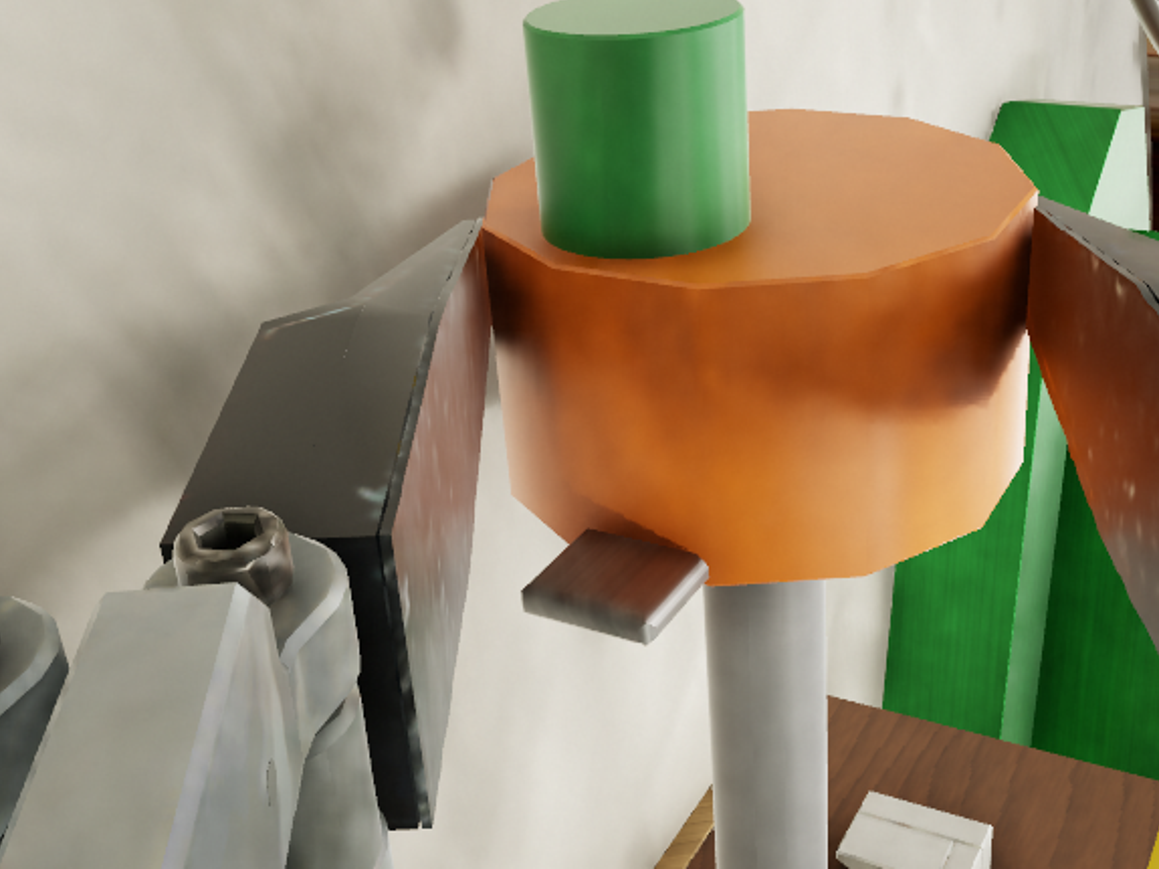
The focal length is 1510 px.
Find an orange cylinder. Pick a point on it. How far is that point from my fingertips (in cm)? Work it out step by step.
Where the fingertips would meet: at (747, 235), depth: about 13.5 cm
Orange cylinder: at (667, 376), depth: about 11.4 cm
Ahead = object depth - fingertip depth = 11.4 - 13.5 = -2.1 cm
Right of the fingertips: about -0.8 cm
Down from the fingertips: about 1.3 cm
Total distance = sqrt(ahead^2 + right^2 + down^2) = sqrt((-2.1)^2 + (-0.8)^2 + 1.3^2) = 2.6 cm
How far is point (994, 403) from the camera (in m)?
0.12
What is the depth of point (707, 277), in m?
0.11
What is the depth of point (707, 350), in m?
0.11
